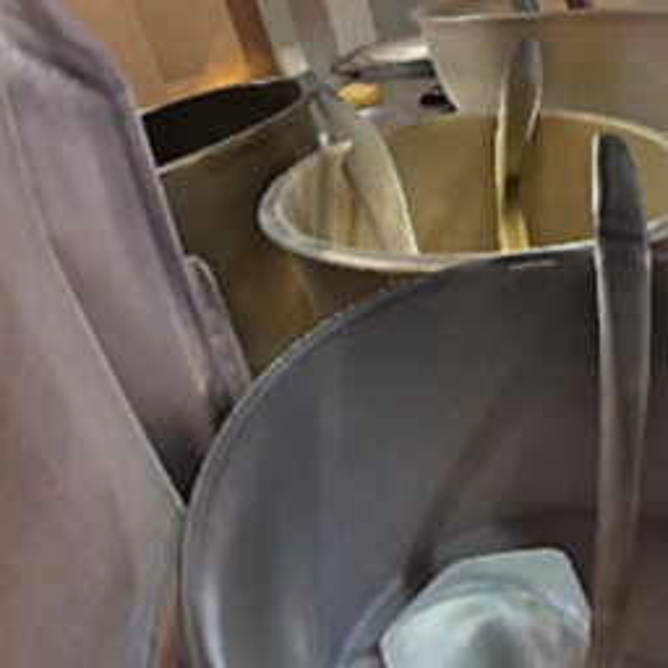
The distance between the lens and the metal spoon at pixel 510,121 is 9 inches.
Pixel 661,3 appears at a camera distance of 16 inches.
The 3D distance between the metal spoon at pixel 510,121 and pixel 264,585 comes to 8 inches.
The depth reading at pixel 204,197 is 9 inches.
